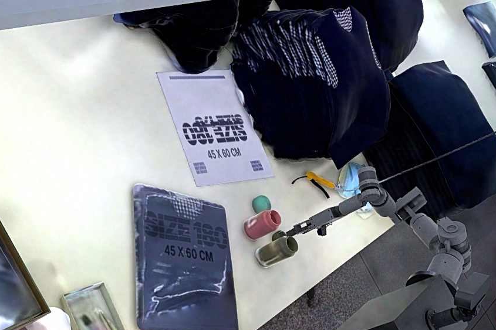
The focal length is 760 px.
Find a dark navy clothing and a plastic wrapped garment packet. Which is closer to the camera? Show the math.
Dark navy clothing: at (363, 121), depth ~ 316.3 cm
Plastic wrapped garment packet: at (190, 275), depth ~ 234.3 cm
Depths: 234.3 < 316.3
Closer: plastic wrapped garment packet
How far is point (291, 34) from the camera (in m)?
2.854
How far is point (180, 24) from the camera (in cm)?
268.9
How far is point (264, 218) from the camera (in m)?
2.574
